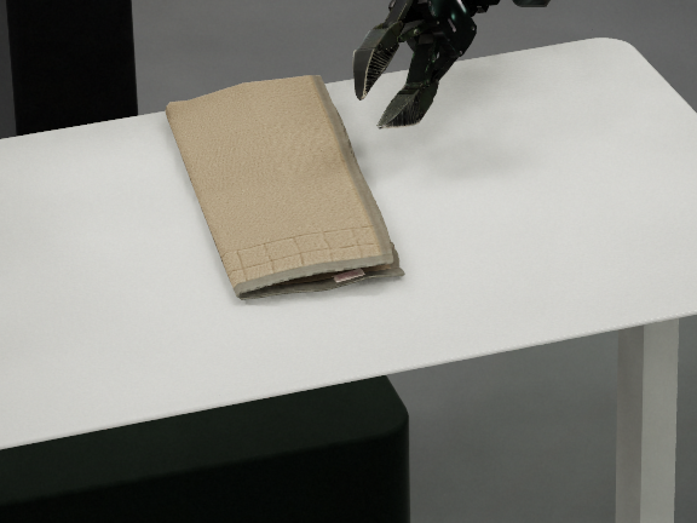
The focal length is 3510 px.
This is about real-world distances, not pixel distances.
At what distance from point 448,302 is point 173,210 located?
1.115 feet

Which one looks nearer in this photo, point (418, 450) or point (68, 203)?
point (68, 203)

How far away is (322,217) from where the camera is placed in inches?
137.72

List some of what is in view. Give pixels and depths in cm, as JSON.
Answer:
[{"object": "brown towel", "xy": [280, 160], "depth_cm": 360.5}]

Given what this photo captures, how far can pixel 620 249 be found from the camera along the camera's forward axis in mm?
3476

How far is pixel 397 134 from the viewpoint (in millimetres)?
3706

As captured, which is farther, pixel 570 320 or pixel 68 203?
pixel 68 203

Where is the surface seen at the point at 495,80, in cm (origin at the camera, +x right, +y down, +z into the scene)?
(16.0, -19.7, 381.4)

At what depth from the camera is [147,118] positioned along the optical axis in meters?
3.76

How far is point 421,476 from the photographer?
4.58m

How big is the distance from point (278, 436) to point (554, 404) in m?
0.75

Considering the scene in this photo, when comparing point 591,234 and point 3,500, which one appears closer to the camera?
point 591,234

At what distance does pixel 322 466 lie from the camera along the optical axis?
405.9 centimetres

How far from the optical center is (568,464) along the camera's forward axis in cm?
459.9

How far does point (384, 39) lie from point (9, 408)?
620 mm

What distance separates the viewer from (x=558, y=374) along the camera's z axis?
4.79 metres

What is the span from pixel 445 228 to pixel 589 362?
1.33m

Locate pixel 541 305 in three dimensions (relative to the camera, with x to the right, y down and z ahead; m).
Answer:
(0.186, 0.043, 3.384)
